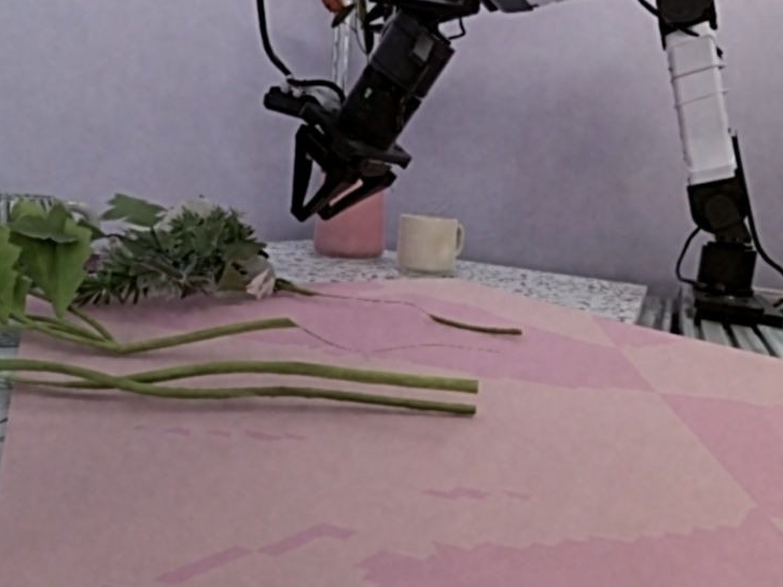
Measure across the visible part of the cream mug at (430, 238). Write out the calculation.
True size: about 8.7 cm
Edge pixels: (427, 274), (433, 216)
Size in the image = sqrt((433 - 427)^2 + (274 - 216)^2) = 58 px
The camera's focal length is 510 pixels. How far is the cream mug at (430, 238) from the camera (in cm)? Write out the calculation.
Distance = focal length * true size / size in the image = 510 * 8.7 / 58 = 76.5 cm
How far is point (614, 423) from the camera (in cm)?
27.1
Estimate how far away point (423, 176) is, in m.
1.091
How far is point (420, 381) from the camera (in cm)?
23.9
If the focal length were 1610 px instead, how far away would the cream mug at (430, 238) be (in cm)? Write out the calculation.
Distance = focal length * true size / size in the image = 1610 * 8.7 / 58 = 241.5 cm
